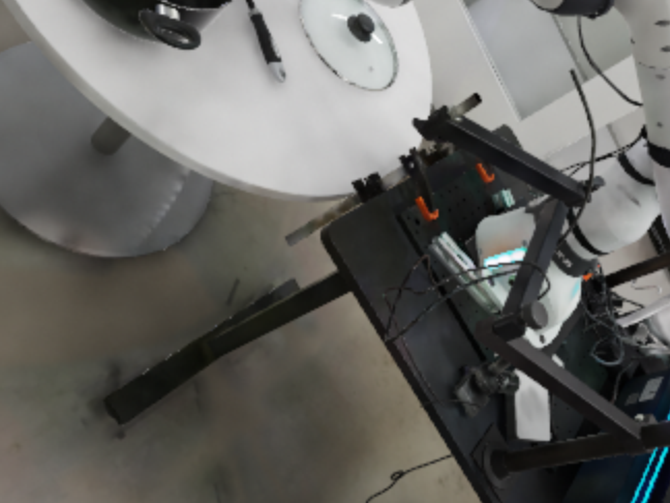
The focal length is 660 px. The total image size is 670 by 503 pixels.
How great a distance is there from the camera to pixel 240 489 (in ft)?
5.380

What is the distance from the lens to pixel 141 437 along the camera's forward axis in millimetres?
1545

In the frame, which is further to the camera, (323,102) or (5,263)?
(5,263)

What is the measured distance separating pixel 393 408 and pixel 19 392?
1033mm

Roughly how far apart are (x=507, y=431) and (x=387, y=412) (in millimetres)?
1105

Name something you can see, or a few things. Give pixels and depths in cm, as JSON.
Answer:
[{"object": "glass pot lid", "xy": [342, 36], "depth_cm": 126.0}]

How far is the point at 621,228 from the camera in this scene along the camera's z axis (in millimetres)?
851

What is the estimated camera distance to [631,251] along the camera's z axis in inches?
96.80

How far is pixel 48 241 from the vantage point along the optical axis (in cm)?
157.0

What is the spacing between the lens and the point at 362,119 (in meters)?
1.255

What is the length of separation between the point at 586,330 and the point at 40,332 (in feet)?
3.727

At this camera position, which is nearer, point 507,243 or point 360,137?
point 507,243

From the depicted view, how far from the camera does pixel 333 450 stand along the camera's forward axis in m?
1.841

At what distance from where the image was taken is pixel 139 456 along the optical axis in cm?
152.8

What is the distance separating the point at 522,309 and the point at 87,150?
136.1 cm

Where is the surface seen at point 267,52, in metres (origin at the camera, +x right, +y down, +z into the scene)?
(-0.109, -0.335, 1.127)

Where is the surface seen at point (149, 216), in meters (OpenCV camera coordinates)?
(-0.458, -0.089, 1.731)
